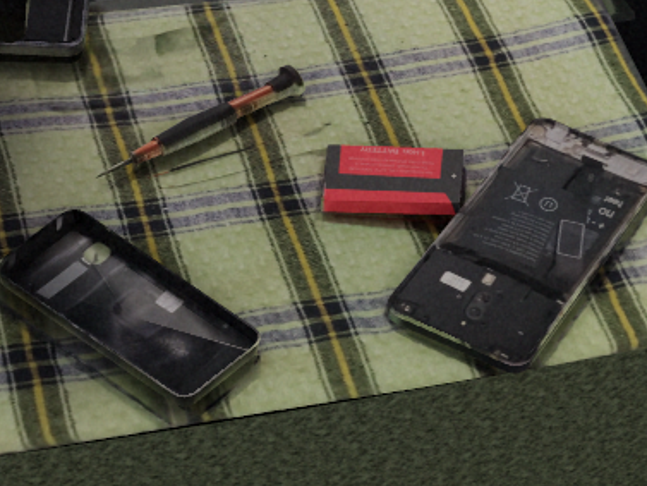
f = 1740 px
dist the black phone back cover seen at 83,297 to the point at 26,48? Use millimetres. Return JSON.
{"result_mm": 174}

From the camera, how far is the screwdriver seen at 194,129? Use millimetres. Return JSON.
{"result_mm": 901}

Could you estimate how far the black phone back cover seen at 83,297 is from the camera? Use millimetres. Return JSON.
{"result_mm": 827}

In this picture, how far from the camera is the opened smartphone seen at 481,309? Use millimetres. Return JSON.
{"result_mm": 824}

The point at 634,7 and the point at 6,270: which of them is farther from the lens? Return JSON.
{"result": "point at 634,7"}

